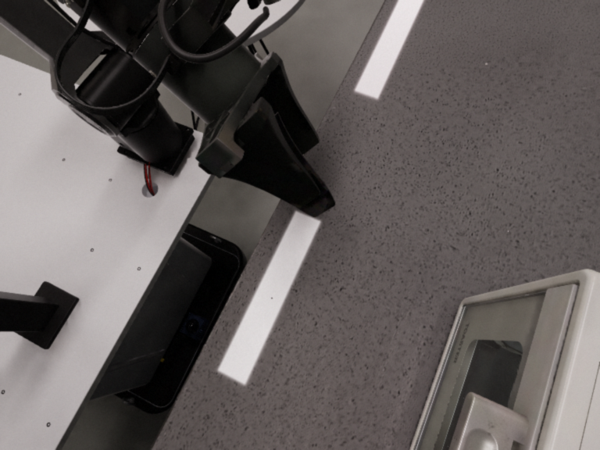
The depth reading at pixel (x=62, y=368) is 46.6 centimetres.
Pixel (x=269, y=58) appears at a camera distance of 22.4 centimetres.
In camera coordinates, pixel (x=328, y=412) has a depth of 34.9 centimetres.
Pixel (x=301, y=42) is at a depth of 154.8 centimetres.
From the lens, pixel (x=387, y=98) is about 45.5 centimetres away.
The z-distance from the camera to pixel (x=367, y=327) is 37.2 centimetres.
